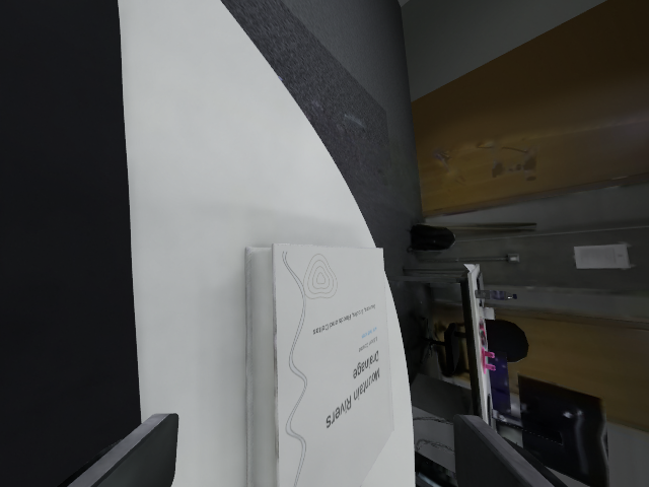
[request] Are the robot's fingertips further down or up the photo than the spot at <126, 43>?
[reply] down
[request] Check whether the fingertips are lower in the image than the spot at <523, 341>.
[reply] yes
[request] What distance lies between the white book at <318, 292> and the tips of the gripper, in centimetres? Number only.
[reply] 10
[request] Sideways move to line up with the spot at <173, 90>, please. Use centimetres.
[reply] 10 to the left
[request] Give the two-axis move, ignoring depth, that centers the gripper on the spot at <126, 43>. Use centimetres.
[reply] 12 to the left, 19 up
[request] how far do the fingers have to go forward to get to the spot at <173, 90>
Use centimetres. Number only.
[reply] 4
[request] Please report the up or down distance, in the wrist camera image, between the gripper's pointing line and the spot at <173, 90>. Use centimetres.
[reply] 18 up
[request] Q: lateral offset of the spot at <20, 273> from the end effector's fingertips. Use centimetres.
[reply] 13 to the left
